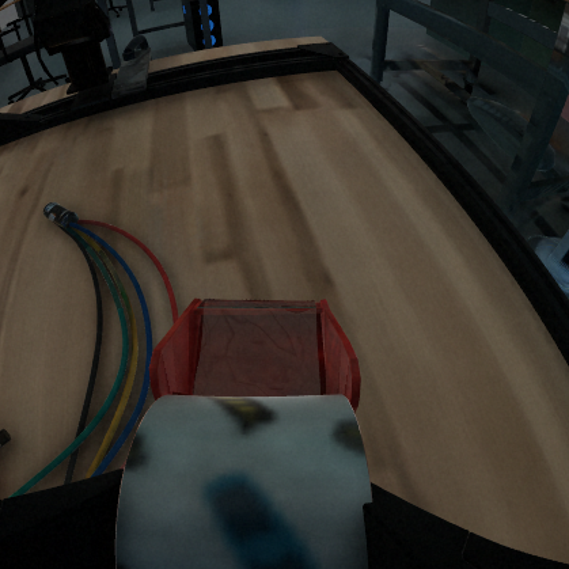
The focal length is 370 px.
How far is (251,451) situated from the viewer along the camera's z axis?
0.071 m

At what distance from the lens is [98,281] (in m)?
0.266

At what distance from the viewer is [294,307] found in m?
0.147

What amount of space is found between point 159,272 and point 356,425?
0.226m

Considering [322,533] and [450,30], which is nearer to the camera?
[322,533]

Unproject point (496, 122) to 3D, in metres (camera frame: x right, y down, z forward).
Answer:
(0.820, -0.604, 1.164)

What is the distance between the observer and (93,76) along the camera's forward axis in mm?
400

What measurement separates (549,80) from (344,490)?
1175 millimetres

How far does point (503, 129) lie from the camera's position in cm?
114.3

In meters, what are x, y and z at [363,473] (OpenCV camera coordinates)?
(0.015, 0.037, 0.065)

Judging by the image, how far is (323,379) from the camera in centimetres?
14.9

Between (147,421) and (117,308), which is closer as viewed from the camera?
(147,421)

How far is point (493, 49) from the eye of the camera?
2.988ft

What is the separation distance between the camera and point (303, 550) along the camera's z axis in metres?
0.056

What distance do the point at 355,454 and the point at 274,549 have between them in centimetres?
2.5

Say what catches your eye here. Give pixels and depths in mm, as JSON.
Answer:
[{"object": "tape roll", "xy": [255, 516], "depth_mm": 59}, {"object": "bench", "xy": [531, 139], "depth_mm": 902}]

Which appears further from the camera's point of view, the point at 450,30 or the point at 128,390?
the point at 450,30

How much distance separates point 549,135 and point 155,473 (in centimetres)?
124.0
